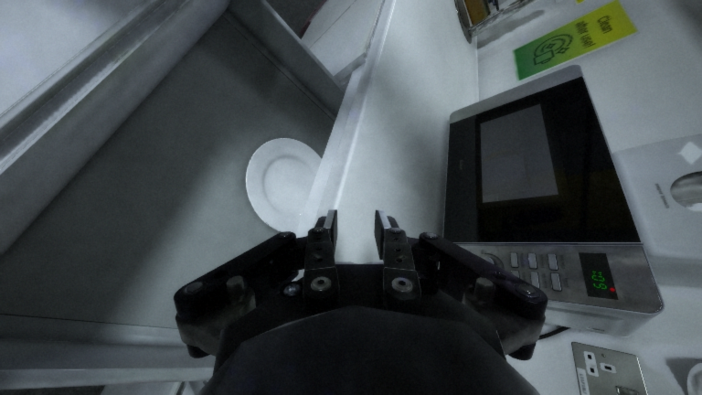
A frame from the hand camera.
<question>I need the offset from my fingertips to pixel (73, 76) along my own left/right, up/down and forward/back axes.</question>
<answer>Approximately 21.2cm left, 10.9cm up and 2.2cm forward.</answer>
<question>side-to-side offset of the microwave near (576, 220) from fingertips</question>
<answer>Approximately 31.8cm right.</answer>
<question>Teleop check — nudging the hand 6cm forward, would it still be short of the microwave? Return a boolean.</question>
<answer>True</answer>
<question>Can you tell me the distance from the gripper's fingers to pixel (47, 241)?</question>
<answer>32.0cm away.</answer>
